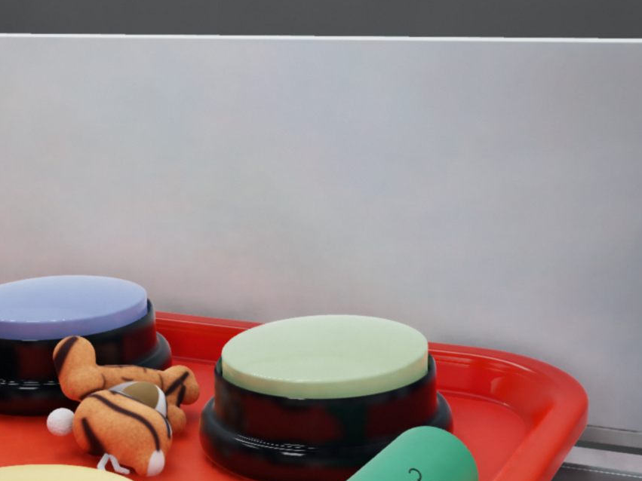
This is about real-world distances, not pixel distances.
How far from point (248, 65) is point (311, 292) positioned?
0.321 feet

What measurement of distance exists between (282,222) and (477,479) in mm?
190

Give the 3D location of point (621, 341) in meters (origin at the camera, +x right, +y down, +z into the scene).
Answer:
(0.114, 0.039, 0.482)

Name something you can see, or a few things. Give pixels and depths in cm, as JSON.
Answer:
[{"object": "light green button", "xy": [348, 375], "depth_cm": 40.0}, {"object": "orange tiger plush toy", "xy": [132, 409], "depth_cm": 41.6}]

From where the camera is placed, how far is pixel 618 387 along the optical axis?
48.6cm

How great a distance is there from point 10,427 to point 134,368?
0.051 metres

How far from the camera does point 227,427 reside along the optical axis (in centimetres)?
41.5

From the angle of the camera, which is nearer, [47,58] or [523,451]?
[523,451]

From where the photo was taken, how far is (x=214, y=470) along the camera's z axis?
0.415 meters

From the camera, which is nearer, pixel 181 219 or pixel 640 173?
pixel 640 173

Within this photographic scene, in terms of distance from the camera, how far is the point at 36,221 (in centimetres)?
57.7

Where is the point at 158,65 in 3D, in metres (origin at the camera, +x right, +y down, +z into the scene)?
(-0.069, -0.074, 0.535)

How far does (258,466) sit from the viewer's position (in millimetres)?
400

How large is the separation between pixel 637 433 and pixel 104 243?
24.3cm

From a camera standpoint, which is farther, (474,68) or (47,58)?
(47,58)

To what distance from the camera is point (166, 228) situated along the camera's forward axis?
55.1cm

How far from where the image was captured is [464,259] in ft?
1.639

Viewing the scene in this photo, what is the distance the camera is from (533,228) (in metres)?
0.485
